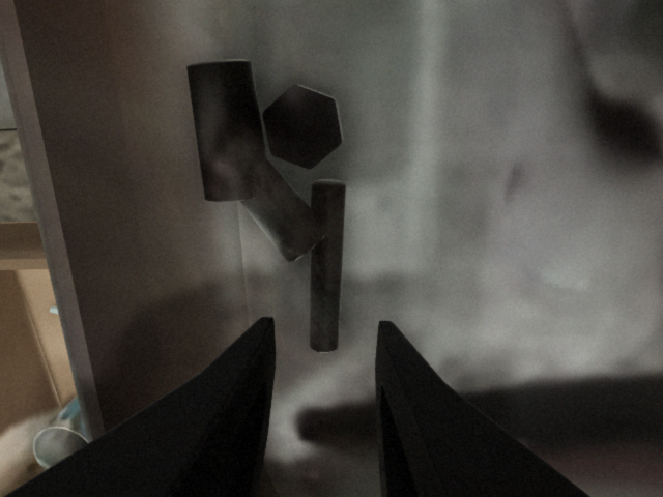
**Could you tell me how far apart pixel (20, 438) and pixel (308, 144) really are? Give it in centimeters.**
~95 centimeters

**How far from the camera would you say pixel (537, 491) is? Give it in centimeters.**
~5 centimeters

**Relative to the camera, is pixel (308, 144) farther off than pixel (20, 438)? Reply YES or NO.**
NO

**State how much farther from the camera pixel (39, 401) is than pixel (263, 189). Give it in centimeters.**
~77 centimeters

